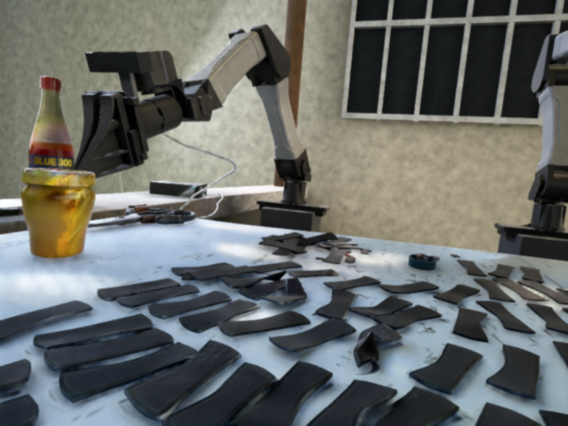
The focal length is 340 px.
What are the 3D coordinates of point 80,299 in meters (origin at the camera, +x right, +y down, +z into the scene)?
(-0.144, 0.061, 0.243)

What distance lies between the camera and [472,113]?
1848mm

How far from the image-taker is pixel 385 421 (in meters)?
0.140

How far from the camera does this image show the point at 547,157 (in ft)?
2.524

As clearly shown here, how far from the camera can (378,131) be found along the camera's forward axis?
199.5 centimetres

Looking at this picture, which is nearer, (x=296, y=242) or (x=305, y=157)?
(x=296, y=242)

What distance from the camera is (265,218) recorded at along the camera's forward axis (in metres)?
0.918

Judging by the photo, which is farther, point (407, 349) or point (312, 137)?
point (312, 137)

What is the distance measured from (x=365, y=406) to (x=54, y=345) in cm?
15.3

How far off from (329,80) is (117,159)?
1.782 m

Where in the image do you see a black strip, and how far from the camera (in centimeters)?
[72,356], 16.7 centimeters

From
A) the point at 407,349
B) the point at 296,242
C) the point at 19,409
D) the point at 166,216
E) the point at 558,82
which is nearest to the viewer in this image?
the point at 19,409

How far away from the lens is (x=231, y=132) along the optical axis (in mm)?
2238

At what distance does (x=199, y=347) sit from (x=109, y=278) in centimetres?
14.1

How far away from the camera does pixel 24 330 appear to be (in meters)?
0.194

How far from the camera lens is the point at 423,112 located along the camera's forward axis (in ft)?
6.274

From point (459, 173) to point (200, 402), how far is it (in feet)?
6.716

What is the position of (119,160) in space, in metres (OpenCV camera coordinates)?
(-0.235, -0.075, 0.492)
